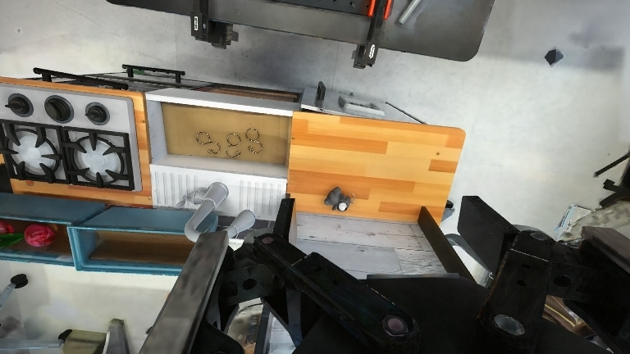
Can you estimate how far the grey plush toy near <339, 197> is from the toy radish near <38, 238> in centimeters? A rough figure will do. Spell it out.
sixty-two centimetres
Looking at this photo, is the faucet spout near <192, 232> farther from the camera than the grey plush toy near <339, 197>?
no
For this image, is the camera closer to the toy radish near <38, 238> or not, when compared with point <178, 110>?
yes
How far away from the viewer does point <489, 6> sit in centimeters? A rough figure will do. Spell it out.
forty-six centimetres
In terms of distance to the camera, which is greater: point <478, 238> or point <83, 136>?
point <83, 136>
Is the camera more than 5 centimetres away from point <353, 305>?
yes
